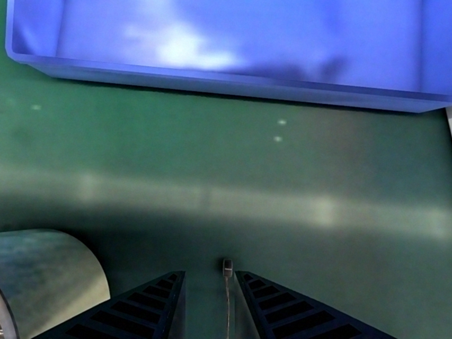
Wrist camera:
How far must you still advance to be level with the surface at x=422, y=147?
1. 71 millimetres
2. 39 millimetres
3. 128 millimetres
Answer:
1
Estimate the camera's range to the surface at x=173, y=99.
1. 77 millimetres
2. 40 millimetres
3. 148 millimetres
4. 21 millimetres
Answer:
3
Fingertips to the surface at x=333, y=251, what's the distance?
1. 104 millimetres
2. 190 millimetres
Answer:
1
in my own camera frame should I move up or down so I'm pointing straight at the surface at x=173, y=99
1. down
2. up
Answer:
2
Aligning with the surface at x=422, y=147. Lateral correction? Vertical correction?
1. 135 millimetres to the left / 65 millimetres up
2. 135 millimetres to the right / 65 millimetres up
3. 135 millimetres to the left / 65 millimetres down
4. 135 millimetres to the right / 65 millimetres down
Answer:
2
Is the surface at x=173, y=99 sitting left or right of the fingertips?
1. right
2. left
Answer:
2
